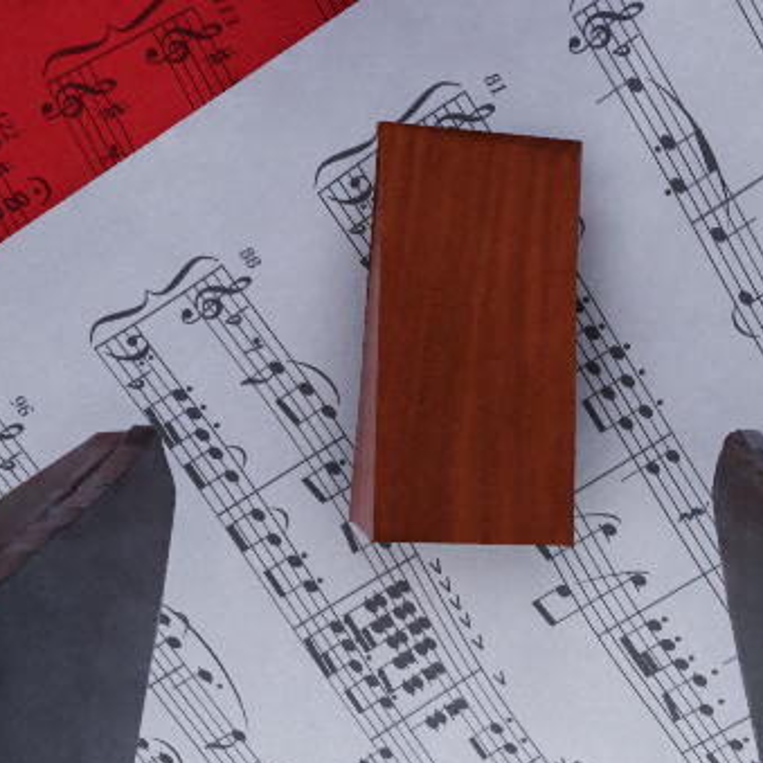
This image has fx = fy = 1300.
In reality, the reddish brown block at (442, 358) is 31 millimetres wide.
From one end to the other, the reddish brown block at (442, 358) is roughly 59 millimetres.
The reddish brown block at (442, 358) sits 182 millimetres from the camera.
